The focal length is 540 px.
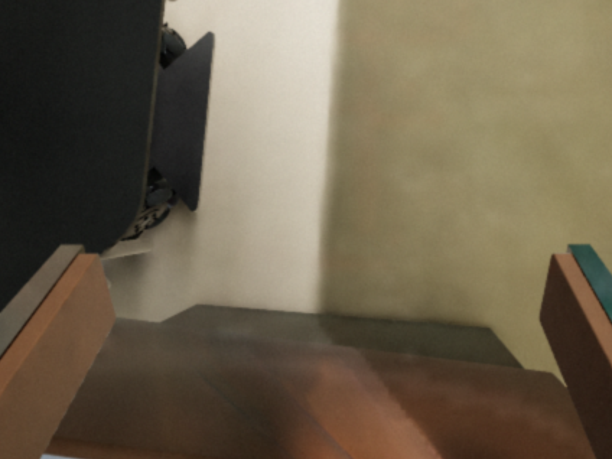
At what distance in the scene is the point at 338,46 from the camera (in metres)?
0.910

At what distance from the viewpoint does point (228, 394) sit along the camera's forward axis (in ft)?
1.439

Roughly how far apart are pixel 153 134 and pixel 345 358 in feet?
1.556

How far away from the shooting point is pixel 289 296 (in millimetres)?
939

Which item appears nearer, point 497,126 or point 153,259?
point 497,126

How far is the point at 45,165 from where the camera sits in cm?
66.0

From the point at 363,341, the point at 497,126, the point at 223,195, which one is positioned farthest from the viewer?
the point at 223,195

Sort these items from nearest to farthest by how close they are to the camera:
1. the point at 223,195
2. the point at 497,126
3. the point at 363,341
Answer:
the point at 363,341 < the point at 497,126 < the point at 223,195

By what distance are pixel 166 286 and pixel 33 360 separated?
0.916 meters

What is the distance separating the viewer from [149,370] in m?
0.478

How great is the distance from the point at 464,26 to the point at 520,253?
1.290 feet

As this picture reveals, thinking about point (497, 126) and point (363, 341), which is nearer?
point (363, 341)

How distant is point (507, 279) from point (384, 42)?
1.468 feet

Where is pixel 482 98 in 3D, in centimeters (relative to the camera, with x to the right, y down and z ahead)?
(29.9, -22.1, 87.6)

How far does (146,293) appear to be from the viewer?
0.977 meters

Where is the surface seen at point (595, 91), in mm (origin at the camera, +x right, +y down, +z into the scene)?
(483, -229, 847)

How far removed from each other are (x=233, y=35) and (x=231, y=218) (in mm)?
320

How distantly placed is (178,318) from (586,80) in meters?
0.753

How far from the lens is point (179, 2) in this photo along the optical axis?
0.950 metres

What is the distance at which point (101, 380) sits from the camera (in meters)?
0.449

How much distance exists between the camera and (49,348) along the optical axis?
0.273ft

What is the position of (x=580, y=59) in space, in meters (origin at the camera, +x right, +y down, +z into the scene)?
(0.462, -0.284, 0.848)

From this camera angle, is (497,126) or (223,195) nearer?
(497,126)
